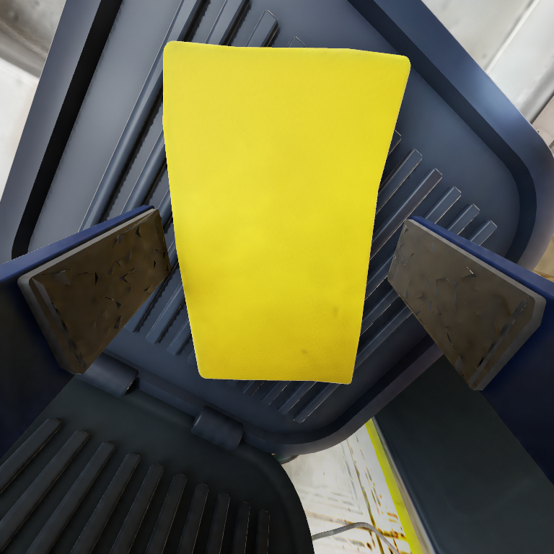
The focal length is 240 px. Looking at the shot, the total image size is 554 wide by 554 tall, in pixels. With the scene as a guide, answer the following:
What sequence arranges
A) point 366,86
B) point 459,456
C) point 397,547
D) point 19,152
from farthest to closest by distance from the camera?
point 397,547 > point 459,456 > point 19,152 > point 366,86

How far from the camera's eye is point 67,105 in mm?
88

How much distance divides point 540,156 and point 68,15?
0.178 metres

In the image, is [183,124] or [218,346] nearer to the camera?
[183,124]

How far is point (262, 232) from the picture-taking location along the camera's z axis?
0.267ft

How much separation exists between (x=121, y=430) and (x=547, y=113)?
3.301 ft

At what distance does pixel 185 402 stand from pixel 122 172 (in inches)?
4.68

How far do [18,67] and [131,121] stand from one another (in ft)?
0.265

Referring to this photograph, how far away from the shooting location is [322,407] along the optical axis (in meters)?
0.141

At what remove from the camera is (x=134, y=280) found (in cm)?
7.1

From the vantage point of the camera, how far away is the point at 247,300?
90 millimetres

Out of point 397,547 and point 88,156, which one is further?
point 397,547

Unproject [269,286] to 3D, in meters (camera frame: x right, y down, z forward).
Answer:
(-0.003, 0.004, 0.088)

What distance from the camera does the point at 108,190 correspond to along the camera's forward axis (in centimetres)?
9.8

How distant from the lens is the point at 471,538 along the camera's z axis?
0.405 m

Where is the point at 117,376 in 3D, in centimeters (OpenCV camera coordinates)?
(-8.1, 5.1, 12.1)

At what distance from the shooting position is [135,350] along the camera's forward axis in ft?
0.418

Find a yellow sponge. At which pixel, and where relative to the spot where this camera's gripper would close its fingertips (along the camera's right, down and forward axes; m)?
[268, 231], offset (-0.004, -0.004, -0.009)
